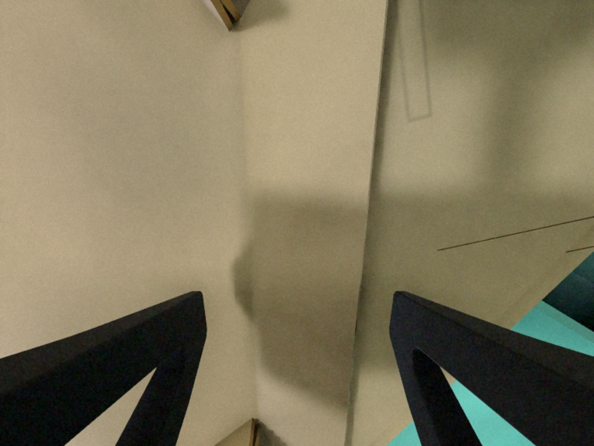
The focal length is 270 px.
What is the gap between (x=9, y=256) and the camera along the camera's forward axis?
3.52 inches

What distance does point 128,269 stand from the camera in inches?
3.57

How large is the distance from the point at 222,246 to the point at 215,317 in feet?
0.091

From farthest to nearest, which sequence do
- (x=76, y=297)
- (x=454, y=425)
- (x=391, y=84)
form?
(x=76, y=297), (x=391, y=84), (x=454, y=425)

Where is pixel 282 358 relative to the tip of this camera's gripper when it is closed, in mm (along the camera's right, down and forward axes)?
(-5, 23, 19)

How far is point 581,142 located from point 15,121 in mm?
160

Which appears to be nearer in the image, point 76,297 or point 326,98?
point 326,98

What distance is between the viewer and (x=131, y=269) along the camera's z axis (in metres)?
0.091

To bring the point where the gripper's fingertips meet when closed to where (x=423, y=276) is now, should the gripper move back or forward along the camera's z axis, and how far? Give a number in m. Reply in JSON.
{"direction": "forward", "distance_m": 0.017}

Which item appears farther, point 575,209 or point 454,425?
point 575,209

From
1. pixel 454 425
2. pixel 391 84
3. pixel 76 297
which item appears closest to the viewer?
pixel 454 425

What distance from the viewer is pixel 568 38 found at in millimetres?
70

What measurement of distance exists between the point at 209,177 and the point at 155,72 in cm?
3.0

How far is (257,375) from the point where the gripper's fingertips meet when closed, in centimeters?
4.8

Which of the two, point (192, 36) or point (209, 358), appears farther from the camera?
point (209, 358)

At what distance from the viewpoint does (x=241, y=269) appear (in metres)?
0.090

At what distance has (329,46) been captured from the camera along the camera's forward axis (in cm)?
5.9

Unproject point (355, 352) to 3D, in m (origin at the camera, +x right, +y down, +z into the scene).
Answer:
(0.022, 0.049, 0.103)

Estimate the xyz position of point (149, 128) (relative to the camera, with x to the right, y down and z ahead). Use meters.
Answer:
(-0.041, -0.026, 0.076)

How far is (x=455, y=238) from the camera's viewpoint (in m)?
0.088

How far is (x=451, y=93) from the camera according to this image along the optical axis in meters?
0.074

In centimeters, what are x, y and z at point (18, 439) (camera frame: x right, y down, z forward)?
(-2.7, 2.1, 2.6)

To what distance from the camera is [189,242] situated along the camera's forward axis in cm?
8.7

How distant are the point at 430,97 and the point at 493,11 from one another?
2.3 cm

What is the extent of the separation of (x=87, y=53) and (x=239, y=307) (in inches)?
3.33

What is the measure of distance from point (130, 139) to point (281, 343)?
7.9 cm

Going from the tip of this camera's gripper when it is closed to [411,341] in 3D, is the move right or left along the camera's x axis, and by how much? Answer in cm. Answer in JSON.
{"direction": "right", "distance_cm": 2.6}
